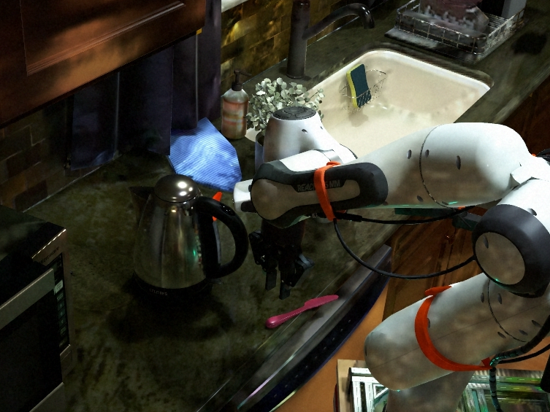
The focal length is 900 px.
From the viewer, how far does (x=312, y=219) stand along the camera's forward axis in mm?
1967

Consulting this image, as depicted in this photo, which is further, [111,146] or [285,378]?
[111,146]

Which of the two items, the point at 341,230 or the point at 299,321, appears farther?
the point at 341,230

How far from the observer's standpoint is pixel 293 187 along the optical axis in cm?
127.1

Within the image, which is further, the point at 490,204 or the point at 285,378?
the point at 285,378

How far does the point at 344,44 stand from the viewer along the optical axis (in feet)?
8.931

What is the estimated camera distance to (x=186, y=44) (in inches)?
81.44

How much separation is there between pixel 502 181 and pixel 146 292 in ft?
2.728

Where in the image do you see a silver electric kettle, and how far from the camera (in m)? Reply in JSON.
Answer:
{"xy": [160, 259], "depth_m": 1.645}

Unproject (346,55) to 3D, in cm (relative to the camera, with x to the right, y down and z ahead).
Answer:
(21.2, -44.5, 266.0)

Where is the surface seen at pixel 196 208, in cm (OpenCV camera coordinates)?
(-14.2, 0.5, 162.5)

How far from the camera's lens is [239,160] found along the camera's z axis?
84.53 inches

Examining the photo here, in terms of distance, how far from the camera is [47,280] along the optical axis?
4.248 ft

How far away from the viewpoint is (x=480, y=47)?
2.697 metres

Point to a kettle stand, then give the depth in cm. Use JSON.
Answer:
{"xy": [163, 302], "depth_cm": 169.6}

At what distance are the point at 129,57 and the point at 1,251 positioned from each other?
0.347 metres

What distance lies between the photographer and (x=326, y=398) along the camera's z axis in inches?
78.40

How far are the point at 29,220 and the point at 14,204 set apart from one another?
0.529m

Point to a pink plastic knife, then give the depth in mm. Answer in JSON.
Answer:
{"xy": [288, 316], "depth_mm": 1693}

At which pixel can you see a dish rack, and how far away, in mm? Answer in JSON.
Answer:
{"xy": [470, 28], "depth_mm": 2757}

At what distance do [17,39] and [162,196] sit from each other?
1.638ft
